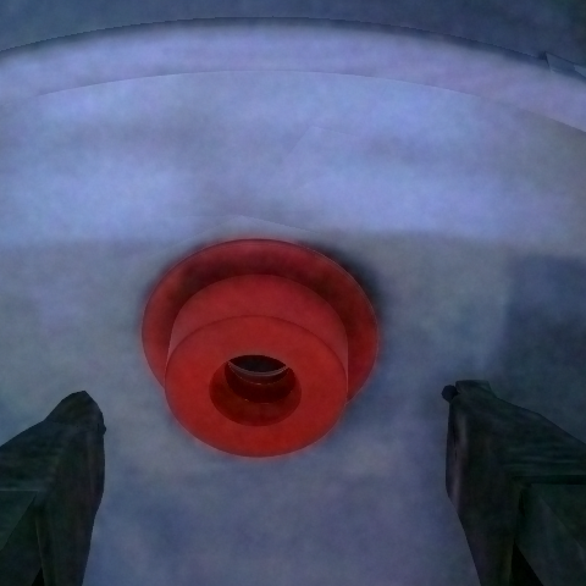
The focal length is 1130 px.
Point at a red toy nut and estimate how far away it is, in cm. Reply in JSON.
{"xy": [245, 302], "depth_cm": 15.0}
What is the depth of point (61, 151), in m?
0.14
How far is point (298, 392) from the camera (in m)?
0.16
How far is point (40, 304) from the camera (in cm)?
16.1
